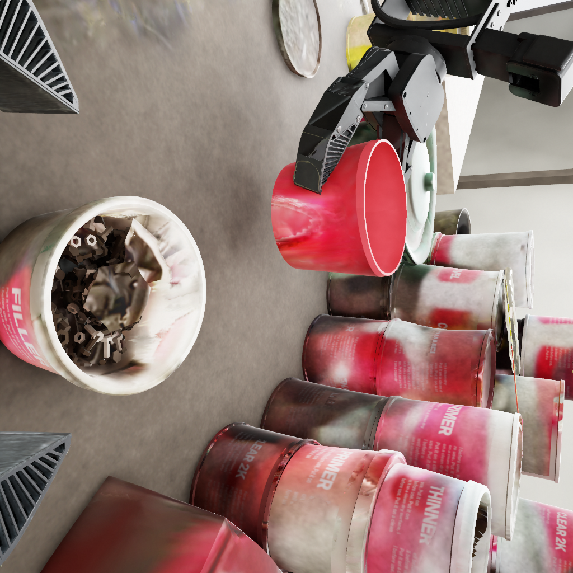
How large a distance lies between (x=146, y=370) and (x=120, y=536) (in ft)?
0.333

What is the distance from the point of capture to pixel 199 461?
40.8 centimetres

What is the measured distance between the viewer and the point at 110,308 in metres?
0.260

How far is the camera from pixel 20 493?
0.447 feet

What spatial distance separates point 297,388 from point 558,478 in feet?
1.001

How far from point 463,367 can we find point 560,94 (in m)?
0.259

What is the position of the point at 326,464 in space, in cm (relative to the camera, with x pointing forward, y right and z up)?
(37.4, 3.1, -13.9)

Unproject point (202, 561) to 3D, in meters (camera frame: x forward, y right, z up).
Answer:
(0.263, -0.046, -0.151)

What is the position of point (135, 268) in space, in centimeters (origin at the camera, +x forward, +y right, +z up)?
(27.0, -8.5, 1.0)

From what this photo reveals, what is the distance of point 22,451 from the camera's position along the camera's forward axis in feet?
0.467

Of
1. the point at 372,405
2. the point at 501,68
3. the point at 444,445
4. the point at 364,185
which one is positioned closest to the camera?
the point at 364,185

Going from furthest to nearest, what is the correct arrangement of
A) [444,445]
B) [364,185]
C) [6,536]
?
[444,445], [364,185], [6,536]

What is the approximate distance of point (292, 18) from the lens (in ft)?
1.684

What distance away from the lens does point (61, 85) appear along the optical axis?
5.88 inches

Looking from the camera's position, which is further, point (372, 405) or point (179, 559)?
point (372, 405)

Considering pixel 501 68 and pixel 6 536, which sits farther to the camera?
pixel 501 68

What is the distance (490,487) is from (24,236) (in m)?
0.379

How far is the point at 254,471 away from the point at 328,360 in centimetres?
20.0

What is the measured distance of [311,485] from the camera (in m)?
0.361

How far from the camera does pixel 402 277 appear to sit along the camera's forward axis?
60.9 centimetres

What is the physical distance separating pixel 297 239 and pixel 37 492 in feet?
0.899

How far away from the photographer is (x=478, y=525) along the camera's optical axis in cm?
36.9
